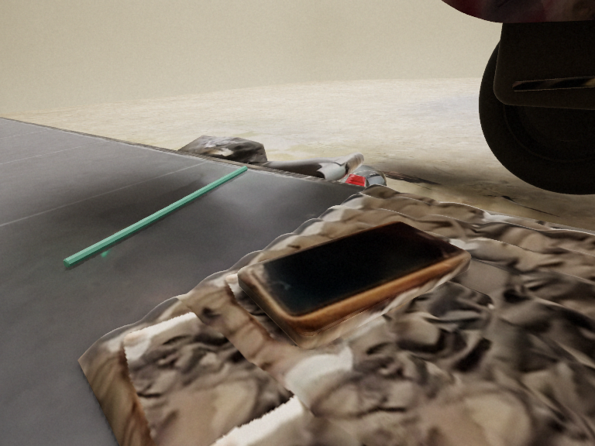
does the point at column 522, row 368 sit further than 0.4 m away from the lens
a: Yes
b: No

b

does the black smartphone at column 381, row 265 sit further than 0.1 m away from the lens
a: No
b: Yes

b

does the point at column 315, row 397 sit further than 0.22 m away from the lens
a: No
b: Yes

a

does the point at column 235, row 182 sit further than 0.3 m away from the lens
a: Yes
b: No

a

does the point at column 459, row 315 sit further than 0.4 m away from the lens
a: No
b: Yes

a

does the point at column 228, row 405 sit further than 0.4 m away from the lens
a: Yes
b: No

b

